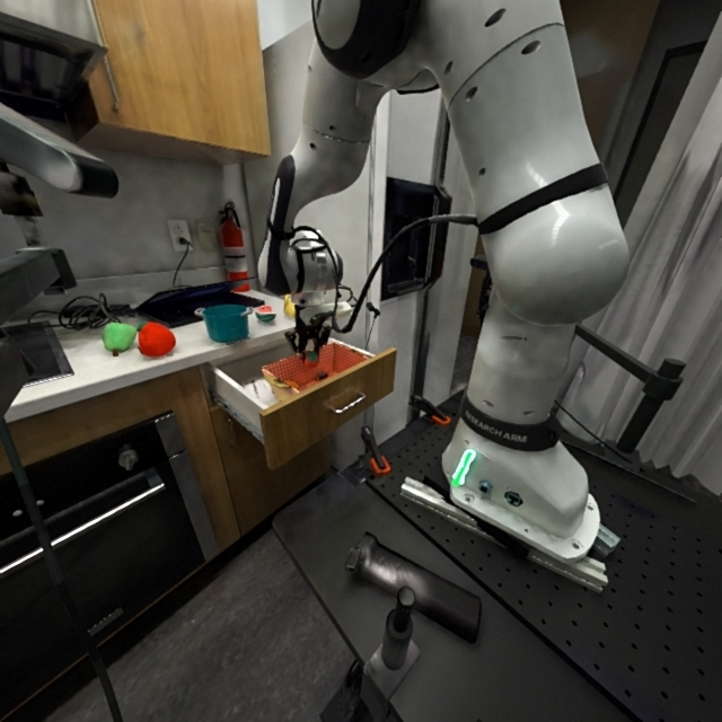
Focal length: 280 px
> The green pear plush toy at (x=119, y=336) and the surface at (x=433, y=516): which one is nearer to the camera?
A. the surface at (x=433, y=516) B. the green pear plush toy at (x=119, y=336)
A
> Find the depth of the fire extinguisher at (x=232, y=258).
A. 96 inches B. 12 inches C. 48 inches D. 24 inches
C
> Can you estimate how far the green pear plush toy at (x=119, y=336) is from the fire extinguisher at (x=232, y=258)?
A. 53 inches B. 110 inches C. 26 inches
C
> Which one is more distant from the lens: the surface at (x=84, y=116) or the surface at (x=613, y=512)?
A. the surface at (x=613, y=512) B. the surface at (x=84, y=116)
B
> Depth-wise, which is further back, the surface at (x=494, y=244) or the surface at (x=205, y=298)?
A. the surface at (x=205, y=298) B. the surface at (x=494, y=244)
A
